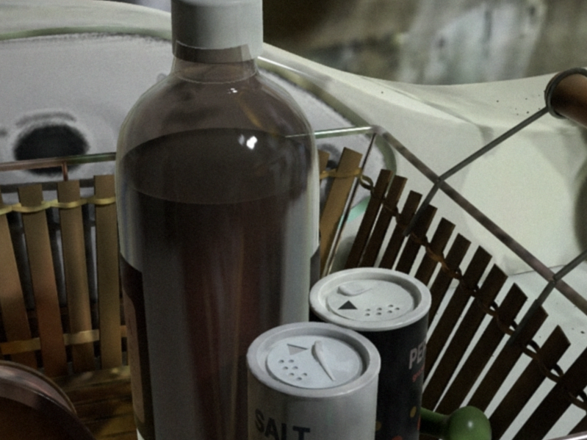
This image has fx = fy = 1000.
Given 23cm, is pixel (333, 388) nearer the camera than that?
No
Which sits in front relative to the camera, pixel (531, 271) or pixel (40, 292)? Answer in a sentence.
In the depth comparison of pixel (531, 271) and pixel (40, 292), the closer one is pixel (40, 292).
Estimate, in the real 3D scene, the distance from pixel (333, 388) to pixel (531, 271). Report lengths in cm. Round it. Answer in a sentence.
As the crow flies, pixel (333, 388) to pixel (531, 271) is 30cm.
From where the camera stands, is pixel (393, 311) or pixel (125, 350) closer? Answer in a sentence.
In the depth comparison of pixel (393, 311) and pixel (125, 350), the closer one is pixel (393, 311).
